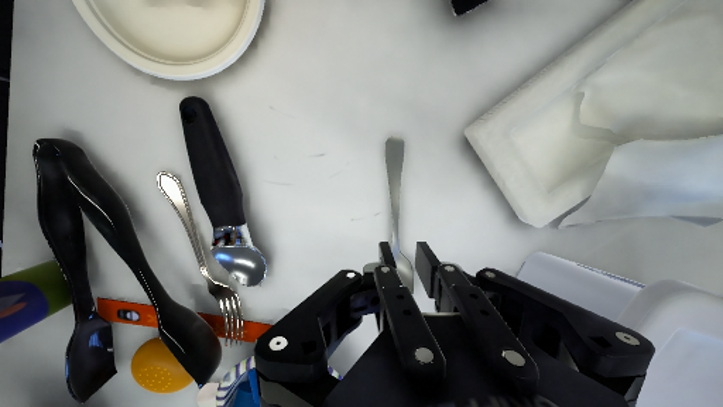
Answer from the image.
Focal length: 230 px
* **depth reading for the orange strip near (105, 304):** 256 millimeters.
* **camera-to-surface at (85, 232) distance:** 239 millimeters.
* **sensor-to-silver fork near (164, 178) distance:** 223 millimeters.
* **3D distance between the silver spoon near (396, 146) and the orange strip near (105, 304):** 356 millimeters.
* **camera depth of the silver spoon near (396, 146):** 218 millimeters.
